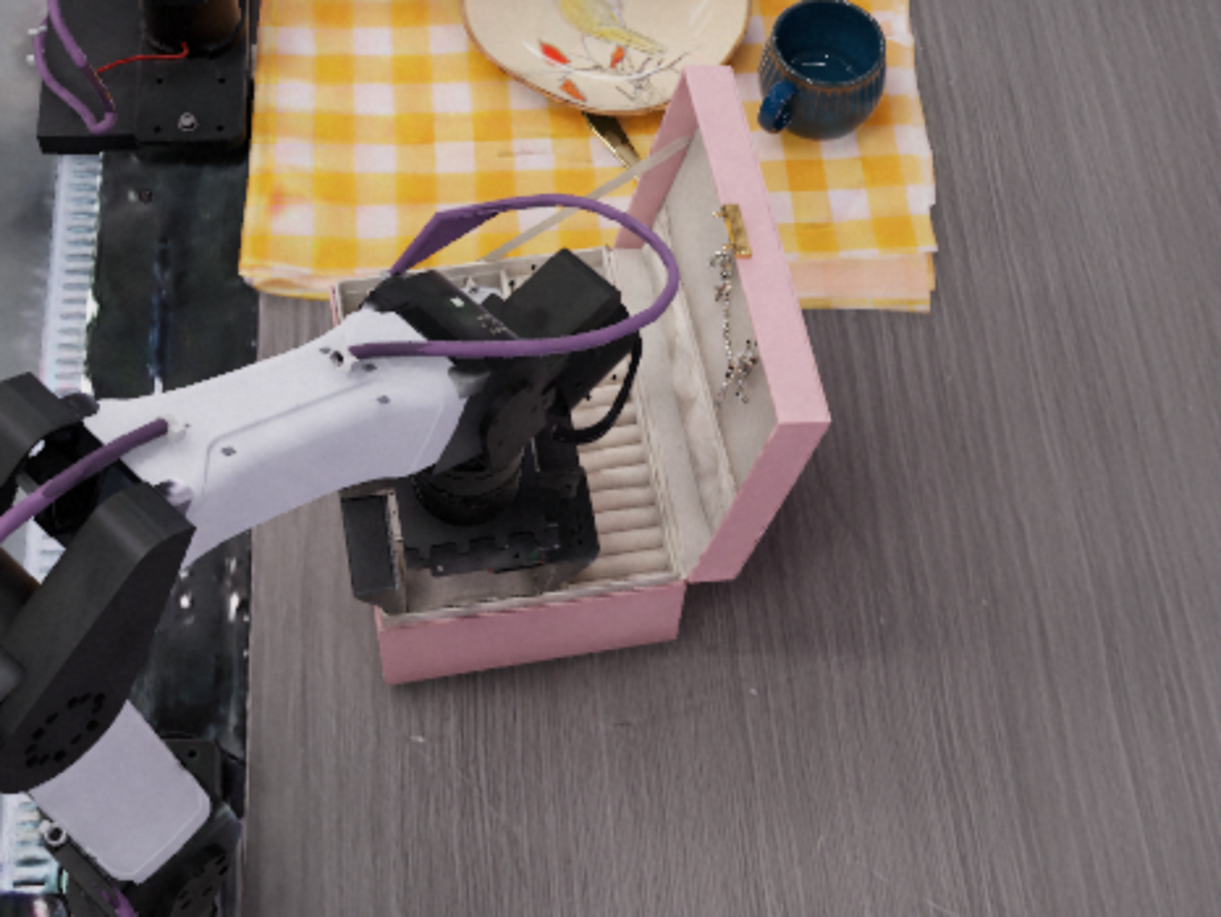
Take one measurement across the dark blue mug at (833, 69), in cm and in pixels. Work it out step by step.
Real size: about 8.6 cm
Edges: (757, 69), (885, 69)
Apparent size = 885 - 757 = 128 px
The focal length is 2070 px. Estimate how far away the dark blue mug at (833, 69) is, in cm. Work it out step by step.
Distance = focal length * real size / apparent size = 2070 * 8.6 / 128 = 139.1 cm
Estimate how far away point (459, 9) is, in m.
1.418
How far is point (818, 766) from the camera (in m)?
1.184
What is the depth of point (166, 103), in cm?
136.4
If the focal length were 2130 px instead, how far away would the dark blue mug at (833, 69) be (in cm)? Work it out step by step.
Distance = focal length * real size / apparent size = 2130 * 8.6 / 128 = 143.1 cm
